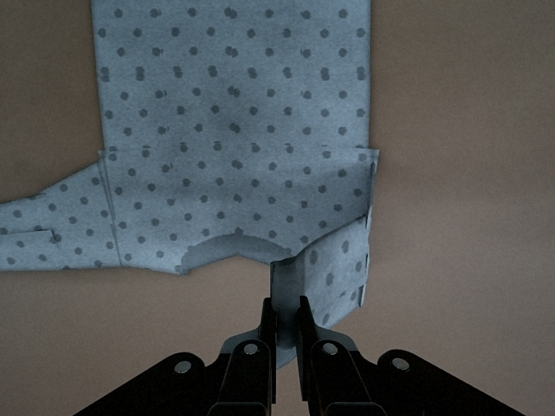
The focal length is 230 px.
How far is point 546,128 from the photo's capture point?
0.241m

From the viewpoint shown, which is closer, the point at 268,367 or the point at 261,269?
the point at 268,367

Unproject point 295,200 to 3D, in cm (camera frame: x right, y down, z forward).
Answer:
(2.0, -0.8, 24.7)

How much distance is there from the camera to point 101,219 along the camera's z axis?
25.2cm

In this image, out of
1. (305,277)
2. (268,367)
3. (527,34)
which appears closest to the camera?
(268,367)

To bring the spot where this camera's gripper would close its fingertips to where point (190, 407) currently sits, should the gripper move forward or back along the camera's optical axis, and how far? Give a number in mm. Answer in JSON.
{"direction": "back", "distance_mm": 56}

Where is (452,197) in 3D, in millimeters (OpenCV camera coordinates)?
(189, -11, 250)

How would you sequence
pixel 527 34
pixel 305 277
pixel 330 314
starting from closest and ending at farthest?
pixel 305 277 → pixel 330 314 → pixel 527 34

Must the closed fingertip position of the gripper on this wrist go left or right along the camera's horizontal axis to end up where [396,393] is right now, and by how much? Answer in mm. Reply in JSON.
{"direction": "right", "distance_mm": 26}

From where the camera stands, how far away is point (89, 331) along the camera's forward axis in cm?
27.0

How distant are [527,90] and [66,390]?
0.619 metres

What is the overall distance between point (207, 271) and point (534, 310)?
0.374 meters

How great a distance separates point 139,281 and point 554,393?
50.4 cm

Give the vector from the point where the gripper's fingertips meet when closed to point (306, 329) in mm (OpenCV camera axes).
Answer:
(7, -9, -31)

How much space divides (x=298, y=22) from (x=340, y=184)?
0.167 m

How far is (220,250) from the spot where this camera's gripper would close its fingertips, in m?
0.154

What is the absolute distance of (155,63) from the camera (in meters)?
0.234

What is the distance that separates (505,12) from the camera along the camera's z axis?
23.0 cm

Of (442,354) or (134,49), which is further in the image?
(442,354)

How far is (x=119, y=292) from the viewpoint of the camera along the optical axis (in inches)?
10.43

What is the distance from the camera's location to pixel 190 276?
0.262 metres

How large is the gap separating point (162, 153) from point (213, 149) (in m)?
0.055

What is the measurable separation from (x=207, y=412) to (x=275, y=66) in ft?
0.863

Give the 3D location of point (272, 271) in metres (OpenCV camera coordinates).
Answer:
(-0.003, 0.031, 0.113)

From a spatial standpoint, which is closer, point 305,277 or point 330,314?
point 305,277

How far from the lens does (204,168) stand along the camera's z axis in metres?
0.244

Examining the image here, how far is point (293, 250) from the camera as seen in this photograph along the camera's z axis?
0.252 m
